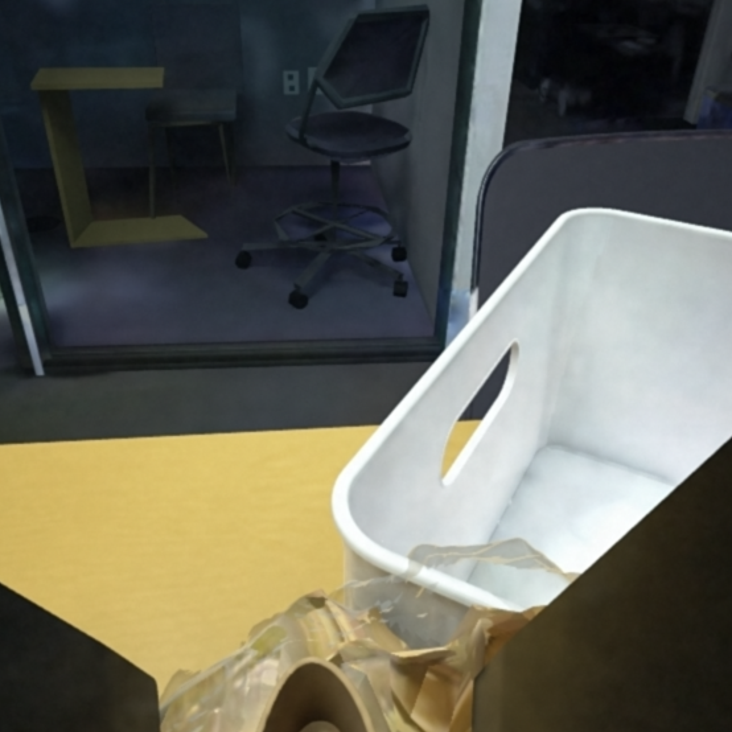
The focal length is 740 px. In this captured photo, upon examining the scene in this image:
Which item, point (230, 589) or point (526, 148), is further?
point (526, 148)

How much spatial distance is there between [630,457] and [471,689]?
1.240ft

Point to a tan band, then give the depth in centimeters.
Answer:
(329, 694), 10.8 centimeters

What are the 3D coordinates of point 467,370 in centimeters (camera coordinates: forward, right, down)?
(29.9, 4.0, 0.2)

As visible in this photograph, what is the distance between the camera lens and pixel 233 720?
0.475 ft

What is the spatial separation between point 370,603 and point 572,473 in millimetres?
281

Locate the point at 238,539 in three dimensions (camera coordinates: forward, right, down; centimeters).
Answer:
(41.2, -7.1, 9.7)

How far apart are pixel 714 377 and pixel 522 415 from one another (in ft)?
0.36

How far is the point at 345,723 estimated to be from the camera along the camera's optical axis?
0.11 meters

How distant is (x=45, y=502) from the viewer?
1.416ft

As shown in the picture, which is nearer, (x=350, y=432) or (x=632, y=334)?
(x=632, y=334)

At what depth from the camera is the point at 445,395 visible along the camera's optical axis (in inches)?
11.09

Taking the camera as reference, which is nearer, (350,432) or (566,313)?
(566,313)

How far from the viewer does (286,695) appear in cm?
10.4

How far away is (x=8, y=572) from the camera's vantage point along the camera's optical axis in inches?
15.25

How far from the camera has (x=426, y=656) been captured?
13.4 centimetres

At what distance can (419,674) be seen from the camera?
129 millimetres

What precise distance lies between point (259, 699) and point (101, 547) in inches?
11.08
